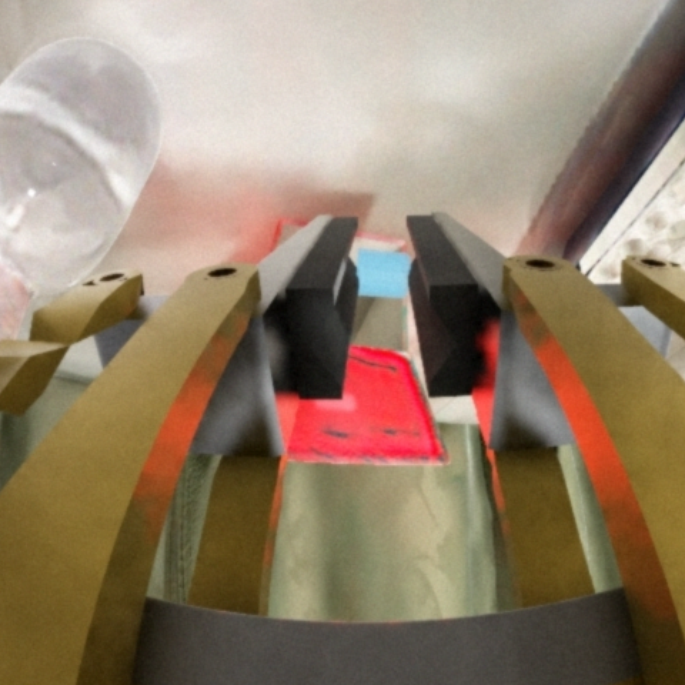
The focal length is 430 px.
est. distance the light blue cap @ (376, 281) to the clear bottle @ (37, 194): 3.8 in
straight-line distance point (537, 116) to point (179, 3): 4.6 in
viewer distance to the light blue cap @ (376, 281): 5.0 in
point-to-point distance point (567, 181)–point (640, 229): 1.3 in
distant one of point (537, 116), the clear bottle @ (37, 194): Point (537, 116)
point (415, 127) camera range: 4.9 in
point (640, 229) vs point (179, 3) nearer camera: Point (179, 3)
